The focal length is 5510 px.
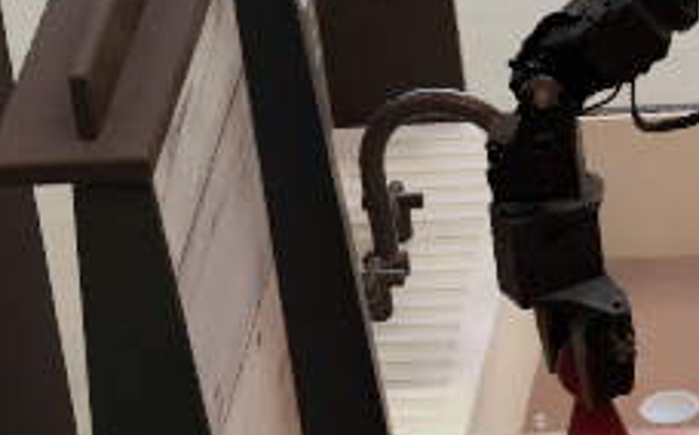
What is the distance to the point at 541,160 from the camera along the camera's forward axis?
2624mm

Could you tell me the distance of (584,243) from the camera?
2.654m

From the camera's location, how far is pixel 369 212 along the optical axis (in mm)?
2971

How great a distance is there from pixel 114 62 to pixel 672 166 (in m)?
0.757

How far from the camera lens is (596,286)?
104.67 inches

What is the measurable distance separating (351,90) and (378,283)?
0.224m

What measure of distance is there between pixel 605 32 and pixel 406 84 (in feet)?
1.869

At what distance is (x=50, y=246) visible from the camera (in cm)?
418.9

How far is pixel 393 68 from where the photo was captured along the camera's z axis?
123.08 inches

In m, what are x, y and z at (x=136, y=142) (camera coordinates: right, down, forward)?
(-0.092, -0.033, 2.387)

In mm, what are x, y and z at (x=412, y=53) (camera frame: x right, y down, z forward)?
(36, -93, 3120)

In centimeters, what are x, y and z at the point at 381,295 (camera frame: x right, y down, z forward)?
(1.7, 4.2, 294.4)

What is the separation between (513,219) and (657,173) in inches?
19.84

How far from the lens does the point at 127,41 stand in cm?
245.6

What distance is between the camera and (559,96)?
260.5 centimetres

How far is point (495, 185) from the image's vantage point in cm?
263.3
